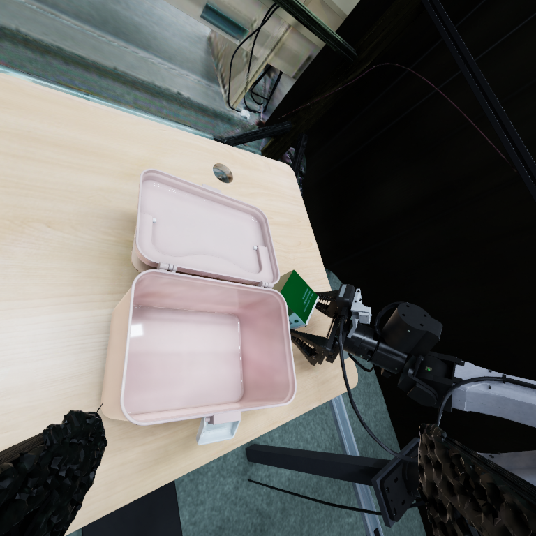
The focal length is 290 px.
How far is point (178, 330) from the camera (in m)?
0.438
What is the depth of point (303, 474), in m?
1.162
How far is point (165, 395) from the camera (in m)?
0.394
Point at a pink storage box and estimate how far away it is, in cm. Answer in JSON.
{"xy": [208, 326], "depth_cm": 47.1}
